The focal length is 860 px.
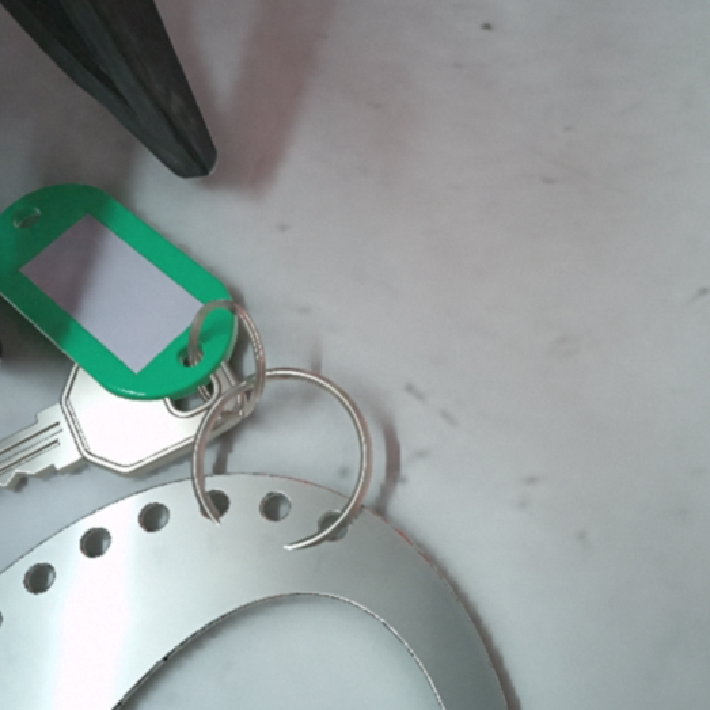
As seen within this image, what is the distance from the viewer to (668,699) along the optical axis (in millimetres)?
99

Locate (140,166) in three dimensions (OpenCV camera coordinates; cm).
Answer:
(-3.6, -3.2, 14.5)

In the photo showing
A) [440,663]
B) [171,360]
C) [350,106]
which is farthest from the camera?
[350,106]

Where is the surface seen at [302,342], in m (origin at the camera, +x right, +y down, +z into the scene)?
(-0.008, -0.002, 0.126)

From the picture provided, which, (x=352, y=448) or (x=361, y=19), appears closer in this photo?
(x=352, y=448)

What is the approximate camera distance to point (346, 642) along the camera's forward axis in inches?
4.13

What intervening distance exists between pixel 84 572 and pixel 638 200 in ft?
0.313

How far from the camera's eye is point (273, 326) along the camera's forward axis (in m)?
0.127

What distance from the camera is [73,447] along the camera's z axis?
0.118 metres

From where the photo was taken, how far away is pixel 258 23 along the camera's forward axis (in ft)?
0.520

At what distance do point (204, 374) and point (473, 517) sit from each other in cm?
4.1

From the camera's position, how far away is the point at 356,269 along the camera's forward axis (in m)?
0.131

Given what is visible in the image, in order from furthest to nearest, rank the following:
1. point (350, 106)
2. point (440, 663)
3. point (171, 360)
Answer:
point (350, 106)
point (171, 360)
point (440, 663)

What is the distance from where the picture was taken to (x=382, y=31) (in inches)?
6.08

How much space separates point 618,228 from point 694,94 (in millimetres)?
30

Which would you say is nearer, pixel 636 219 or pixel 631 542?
pixel 631 542

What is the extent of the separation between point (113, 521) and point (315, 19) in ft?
0.320

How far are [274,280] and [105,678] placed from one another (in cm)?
6.0

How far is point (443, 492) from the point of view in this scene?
0.113 metres

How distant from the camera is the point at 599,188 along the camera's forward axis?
134 mm

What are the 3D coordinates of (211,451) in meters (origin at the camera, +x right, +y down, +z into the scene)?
(-0.020, 0.013, 0.119)

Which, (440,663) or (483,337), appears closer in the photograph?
(440,663)

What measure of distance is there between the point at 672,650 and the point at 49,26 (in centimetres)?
12.0
